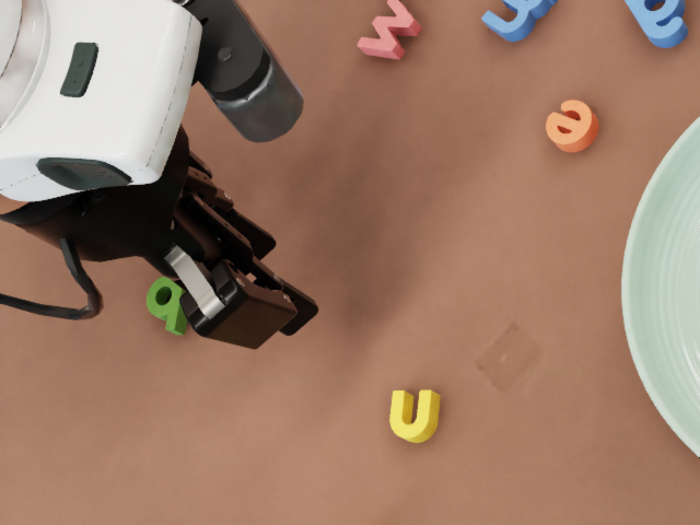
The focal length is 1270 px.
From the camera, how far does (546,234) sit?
64.1 centimetres

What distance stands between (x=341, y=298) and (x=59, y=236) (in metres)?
0.219

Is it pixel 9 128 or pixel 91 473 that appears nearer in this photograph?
pixel 9 128

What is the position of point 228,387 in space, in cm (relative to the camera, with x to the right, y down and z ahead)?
(-6.9, 7.0, 71.2)

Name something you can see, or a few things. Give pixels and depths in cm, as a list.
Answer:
- orange round letter (564, 129): 64.6 cm

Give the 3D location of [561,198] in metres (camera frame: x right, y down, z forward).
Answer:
(0.108, -0.033, 0.643)

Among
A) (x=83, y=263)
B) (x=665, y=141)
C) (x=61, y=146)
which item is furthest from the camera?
(x=83, y=263)

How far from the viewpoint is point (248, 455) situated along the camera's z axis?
2.259ft

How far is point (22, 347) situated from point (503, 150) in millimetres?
340

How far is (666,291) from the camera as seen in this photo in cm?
56.0

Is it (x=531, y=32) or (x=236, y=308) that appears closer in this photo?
(x=236, y=308)

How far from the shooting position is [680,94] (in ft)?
2.063

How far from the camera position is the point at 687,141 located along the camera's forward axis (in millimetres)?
557

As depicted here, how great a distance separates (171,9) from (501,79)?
0.286 meters

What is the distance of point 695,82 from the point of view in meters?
0.627

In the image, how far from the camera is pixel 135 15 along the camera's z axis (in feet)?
1.452

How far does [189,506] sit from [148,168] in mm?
315

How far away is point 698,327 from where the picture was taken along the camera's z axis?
55.3 centimetres
